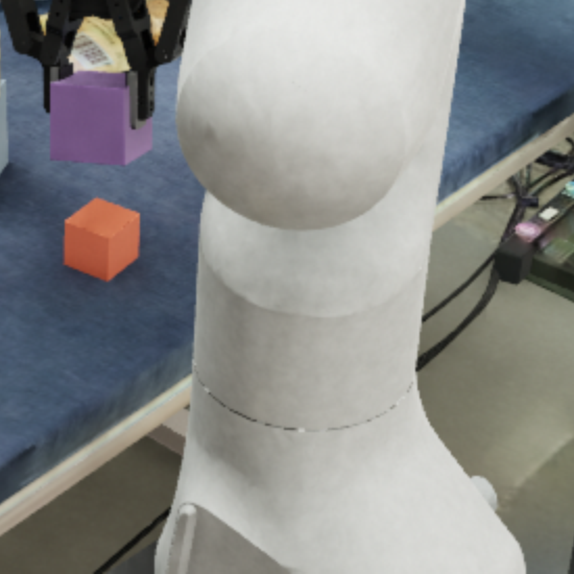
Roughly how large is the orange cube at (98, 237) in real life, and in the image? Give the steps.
True size ≈ 5.3 cm
Edge pixels: (65, 225), (137, 252)
Size in pixels = √((137 − 65)² + (252 − 225)²) = 77 px
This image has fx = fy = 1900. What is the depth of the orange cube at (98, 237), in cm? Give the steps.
Depth = focal length × true size / size in pixels = 1900 × 5.3 / 77 = 130.8 cm
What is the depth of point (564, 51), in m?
1.596
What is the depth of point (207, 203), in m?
0.897
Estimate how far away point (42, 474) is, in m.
1.117
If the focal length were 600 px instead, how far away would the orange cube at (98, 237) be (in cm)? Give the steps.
Depth = focal length × true size / size in pixels = 600 × 5.3 / 77 = 41.3 cm
